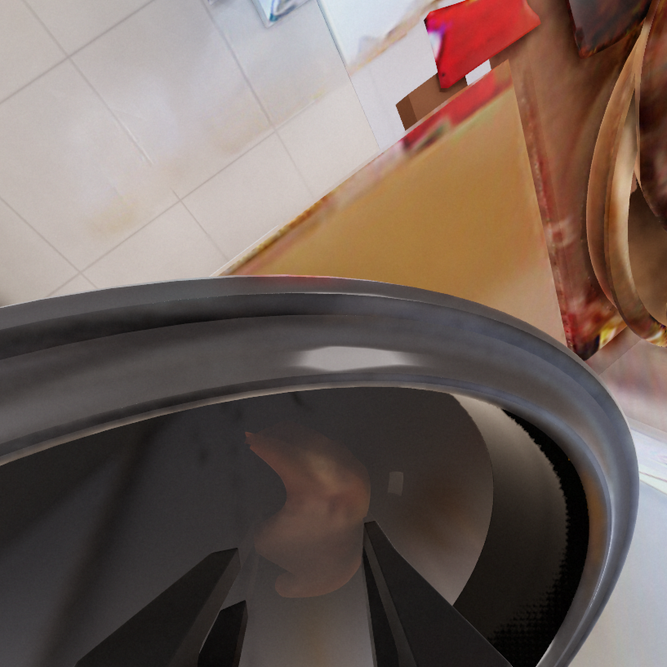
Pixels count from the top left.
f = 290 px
range the surface at x=607, y=467 to the red wrapper seen at x=499, y=24 ... 241 mm
the red wrapper seen at x=499, y=24 distance from viewpoint ... 195 mm
farther from camera (the surface at x=84, y=356 vs the surface at x=626, y=259) ... the surface at x=626, y=259
line length the surface at x=84, y=356 to the surface at x=664, y=300 ... 419 mm
lens-to-surface at x=664, y=125 distance ... 182 mm
d(the surface at x=664, y=125, the surface at x=626, y=259) ... 73 mm
